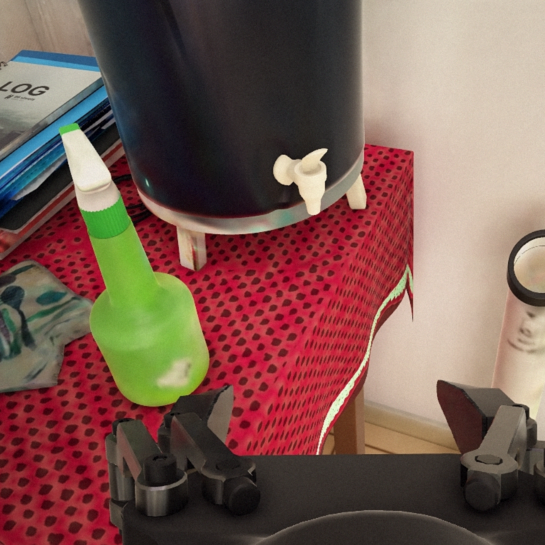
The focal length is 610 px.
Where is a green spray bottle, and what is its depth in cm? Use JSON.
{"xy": [123, 323], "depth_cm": 45.7}
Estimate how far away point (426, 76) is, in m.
0.762
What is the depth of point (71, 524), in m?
0.439
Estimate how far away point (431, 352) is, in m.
1.106
